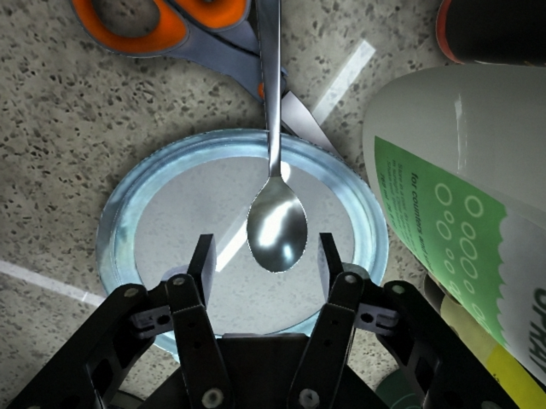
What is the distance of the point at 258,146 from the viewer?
0.552ft

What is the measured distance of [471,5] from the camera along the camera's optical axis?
13.0cm

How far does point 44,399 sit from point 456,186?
0.471 feet

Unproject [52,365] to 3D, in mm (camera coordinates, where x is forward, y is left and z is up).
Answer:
(93, 68, -50)

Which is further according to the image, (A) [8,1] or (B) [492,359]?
(B) [492,359]

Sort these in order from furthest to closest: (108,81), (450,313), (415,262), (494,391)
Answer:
(415,262), (450,313), (108,81), (494,391)

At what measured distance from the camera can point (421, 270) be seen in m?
0.23

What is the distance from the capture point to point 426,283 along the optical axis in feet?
0.75

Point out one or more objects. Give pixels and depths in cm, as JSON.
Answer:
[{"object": "orange handled scissors", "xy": [194, 19], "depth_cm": 13.7}, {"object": "metal spoon", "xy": [284, 221], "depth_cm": 19.9}]

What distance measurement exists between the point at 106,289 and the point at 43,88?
12.3 cm

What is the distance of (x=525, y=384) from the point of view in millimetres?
148

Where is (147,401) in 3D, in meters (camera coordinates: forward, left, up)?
(0.085, 0.036, -0.056)

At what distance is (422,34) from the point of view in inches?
6.36

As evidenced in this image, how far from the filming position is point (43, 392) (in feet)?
0.28

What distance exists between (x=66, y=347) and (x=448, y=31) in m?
0.21

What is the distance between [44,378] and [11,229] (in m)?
0.14

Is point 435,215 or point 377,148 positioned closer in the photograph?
point 435,215

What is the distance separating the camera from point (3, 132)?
16.3 centimetres
